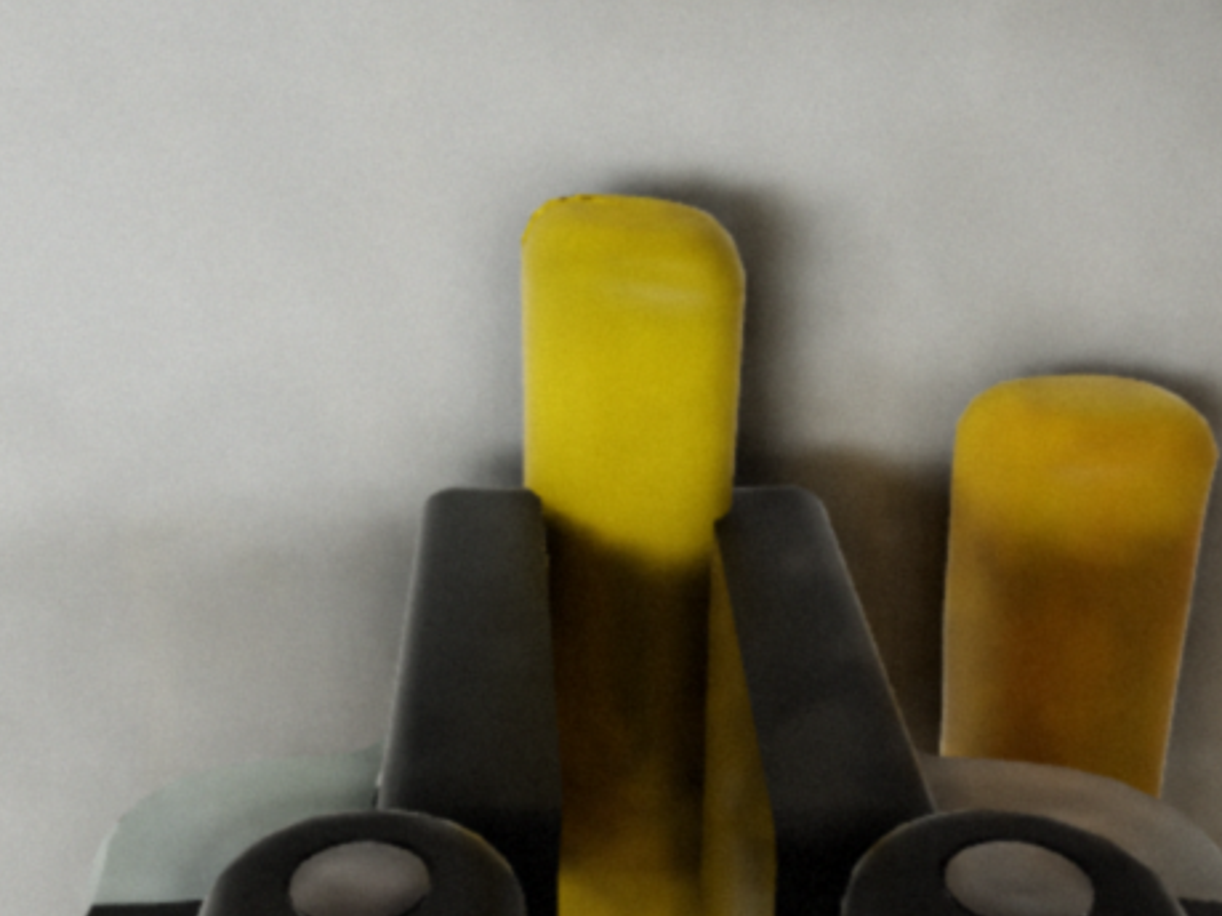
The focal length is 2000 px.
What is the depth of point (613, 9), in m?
0.112
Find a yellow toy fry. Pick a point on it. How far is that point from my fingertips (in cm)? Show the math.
Where the fingertips would meet: pixel (618, 644), depth ≈ 11.6 cm
Yellow toy fry: pixel (1092, 576), depth ≈ 11.0 cm
Forward = object depth - fingertip depth = 11.0 - 11.6 = -0.6 cm
Right of the fingertips ≈ 2.6 cm
Down from the fingertips ≈ -0.4 cm
Straight-line distance = √(forward² + right² + down²) = √((-0.6)² + 2.6² + (-0.4)²) = 2.7 cm
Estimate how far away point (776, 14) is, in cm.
11.2
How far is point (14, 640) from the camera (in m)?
0.124
